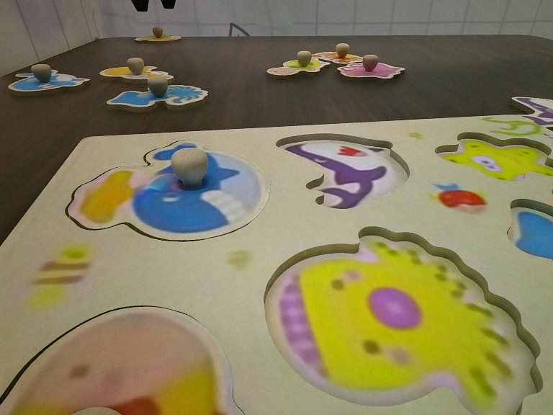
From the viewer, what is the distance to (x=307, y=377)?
78 mm

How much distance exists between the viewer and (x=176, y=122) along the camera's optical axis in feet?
0.72

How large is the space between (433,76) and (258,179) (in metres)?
0.24

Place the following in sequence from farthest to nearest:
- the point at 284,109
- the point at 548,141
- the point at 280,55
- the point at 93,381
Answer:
the point at 280,55 → the point at 284,109 → the point at 548,141 → the point at 93,381

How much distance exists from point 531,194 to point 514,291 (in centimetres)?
5.6

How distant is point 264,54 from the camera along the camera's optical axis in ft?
1.35

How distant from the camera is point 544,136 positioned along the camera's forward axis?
0.18 metres

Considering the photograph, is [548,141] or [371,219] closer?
[371,219]

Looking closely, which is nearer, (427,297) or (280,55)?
(427,297)

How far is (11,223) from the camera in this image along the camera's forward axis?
0.428ft

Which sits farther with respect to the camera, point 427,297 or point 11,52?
point 11,52

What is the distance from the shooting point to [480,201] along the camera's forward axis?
0.427 feet

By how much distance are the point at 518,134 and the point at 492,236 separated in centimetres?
9.6

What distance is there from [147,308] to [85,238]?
0.124 ft

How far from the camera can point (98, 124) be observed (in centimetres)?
21.8

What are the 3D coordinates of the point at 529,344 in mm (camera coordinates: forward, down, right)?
(84, 30, 55)

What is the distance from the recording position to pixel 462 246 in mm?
109

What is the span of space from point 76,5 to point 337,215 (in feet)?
1.66

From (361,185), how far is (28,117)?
20.3cm

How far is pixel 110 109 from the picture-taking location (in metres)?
0.24

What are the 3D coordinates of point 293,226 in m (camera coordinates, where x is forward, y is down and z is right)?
(0.118, 0.006, 0.005)

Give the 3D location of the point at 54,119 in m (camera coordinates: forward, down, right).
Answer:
(0.226, -0.052, -0.131)

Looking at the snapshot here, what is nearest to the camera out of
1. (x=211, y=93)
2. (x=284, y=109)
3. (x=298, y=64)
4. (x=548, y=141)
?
(x=548, y=141)
